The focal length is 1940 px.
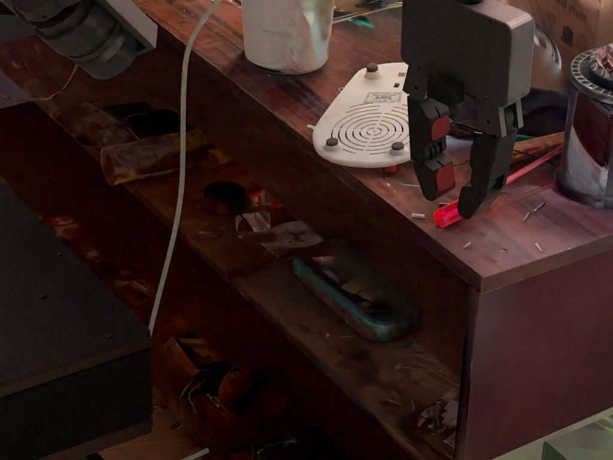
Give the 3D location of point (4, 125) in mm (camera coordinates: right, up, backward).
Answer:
(-639, 221, -4102)

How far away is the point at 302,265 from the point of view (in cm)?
299.8

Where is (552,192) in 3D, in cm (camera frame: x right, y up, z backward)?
(33.0, 5.0, -260.0)

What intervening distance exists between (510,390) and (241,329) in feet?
3.320

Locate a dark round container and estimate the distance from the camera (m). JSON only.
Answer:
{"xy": [219, 196], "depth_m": 3.165}

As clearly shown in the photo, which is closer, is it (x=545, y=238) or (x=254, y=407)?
(x=545, y=238)

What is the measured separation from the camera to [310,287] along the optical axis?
2990 millimetres

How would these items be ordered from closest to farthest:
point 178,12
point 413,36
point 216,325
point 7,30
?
point 413,36 → point 7,30 → point 178,12 → point 216,325

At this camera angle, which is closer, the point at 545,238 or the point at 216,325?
the point at 545,238

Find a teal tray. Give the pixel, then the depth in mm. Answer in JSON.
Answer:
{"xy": [333, 278], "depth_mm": 2969}

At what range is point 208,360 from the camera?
11.183 feet

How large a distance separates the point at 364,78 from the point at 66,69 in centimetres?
94.2

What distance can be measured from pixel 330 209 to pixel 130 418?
526mm

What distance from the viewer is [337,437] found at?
10.613ft

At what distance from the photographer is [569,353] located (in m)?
2.590

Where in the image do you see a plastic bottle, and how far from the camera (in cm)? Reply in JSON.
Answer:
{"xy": [161, 154], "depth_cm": 322.4}

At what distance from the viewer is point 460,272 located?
2.457m

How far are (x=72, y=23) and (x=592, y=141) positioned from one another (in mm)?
705

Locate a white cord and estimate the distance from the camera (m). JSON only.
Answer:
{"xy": [182, 145], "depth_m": 3.002}

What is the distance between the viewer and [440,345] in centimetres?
287.9

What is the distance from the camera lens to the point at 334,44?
2955 mm
